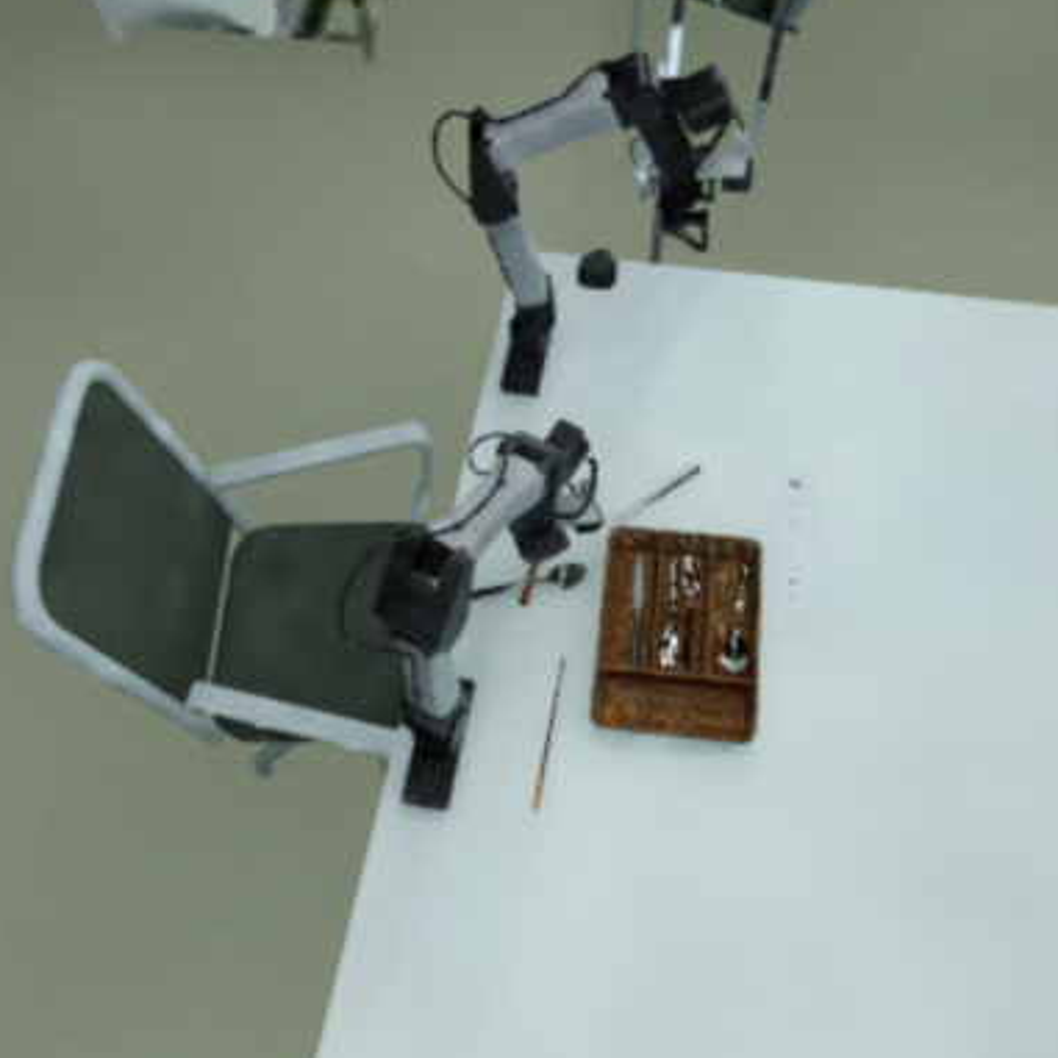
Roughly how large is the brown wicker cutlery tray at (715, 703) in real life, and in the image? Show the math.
Physical span ≈ 32.7 cm
Opposite edges: (672, 735), (692, 533)
Span in the image = √((692 − 672)² + (735 − 533)²) = 203 px
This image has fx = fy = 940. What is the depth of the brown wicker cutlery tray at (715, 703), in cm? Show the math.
Distance = focal length × physical span / span in the image = 940 × 32.7 / 203 = 151.4 cm
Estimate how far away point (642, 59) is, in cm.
122.1
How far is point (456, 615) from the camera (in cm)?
105.0
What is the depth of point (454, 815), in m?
1.36
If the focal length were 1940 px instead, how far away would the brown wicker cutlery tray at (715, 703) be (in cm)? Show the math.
Distance = focal length × physical span / span in the image = 1940 × 32.7 / 203 = 312.5 cm
